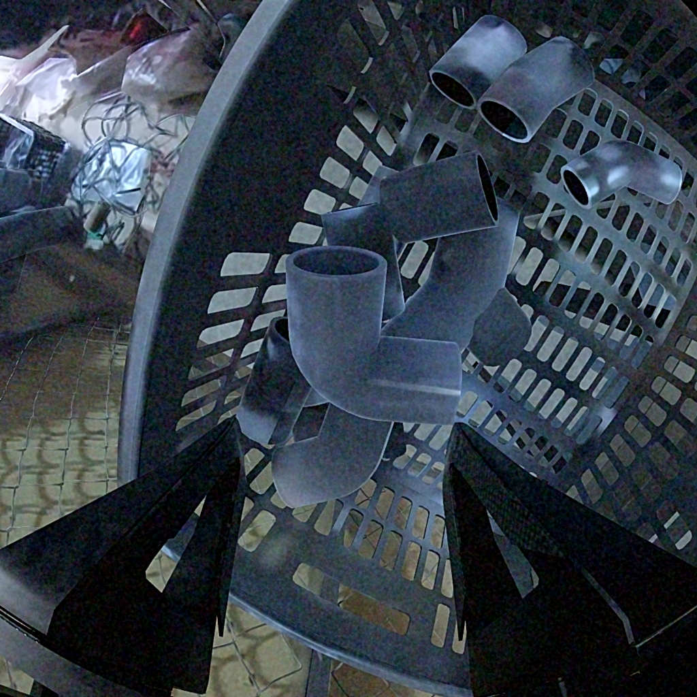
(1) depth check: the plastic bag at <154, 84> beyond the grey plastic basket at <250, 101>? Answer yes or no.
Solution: yes
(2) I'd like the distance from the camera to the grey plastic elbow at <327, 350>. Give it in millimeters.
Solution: 155 millimeters
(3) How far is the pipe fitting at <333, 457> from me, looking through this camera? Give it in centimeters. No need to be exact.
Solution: 21 centimeters
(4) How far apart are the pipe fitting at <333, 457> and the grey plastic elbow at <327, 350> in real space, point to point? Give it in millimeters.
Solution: 83 millimeters
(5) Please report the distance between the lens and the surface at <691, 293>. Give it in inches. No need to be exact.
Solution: 7 inches
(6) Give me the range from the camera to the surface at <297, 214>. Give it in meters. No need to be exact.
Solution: 0.16 meters
